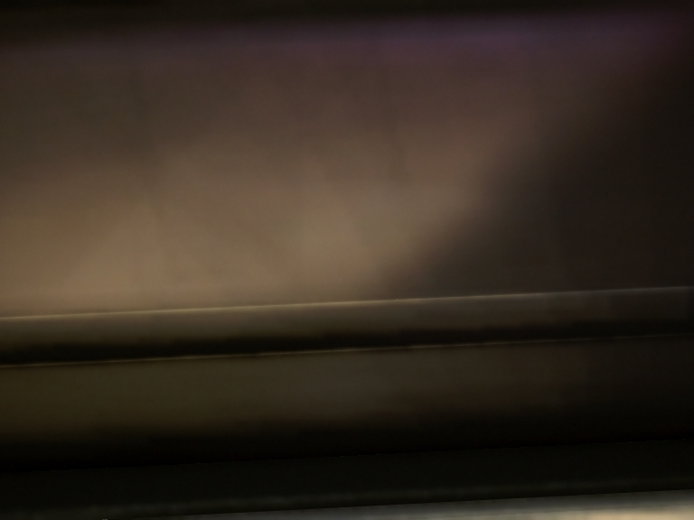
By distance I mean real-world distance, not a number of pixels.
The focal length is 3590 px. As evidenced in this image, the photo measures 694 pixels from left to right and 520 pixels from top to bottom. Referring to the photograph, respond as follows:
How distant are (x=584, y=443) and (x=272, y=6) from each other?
145mm

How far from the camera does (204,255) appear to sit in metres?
0.725

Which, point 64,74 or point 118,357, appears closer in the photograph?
point 64,74

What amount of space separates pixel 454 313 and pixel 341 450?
0.047m

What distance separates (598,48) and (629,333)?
0.270 ft

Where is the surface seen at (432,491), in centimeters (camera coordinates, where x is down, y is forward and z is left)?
(5.0, 76.9, -1.8)

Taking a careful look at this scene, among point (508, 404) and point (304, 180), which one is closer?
point (304, 180)

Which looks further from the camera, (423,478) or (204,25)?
(423,478)

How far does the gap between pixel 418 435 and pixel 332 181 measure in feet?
0.266

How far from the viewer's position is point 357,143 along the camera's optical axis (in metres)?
0.713

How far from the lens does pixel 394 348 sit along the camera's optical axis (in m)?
0.760

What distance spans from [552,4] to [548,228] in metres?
0.055

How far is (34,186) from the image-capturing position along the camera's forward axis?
2.328ft

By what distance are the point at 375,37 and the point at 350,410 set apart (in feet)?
0.341

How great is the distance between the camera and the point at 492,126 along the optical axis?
71.4 cm

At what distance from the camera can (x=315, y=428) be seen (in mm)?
771

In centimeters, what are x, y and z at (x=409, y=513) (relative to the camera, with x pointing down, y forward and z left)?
(5.4, 76.7, -1.3)

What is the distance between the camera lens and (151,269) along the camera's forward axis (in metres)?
0.726

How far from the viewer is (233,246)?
2.378 feet

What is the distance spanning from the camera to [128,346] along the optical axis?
0.747 metres

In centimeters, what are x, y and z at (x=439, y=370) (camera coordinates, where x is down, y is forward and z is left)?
(2.4, 76.5, -2.0)
